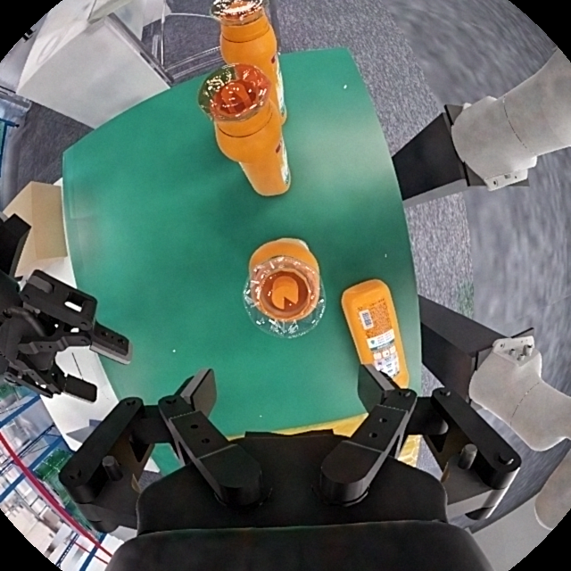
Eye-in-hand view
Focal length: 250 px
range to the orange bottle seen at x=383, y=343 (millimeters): 407
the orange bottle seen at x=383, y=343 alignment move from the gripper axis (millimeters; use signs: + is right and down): +174, +66
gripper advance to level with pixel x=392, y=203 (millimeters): 304
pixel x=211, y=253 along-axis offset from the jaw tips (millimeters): 334
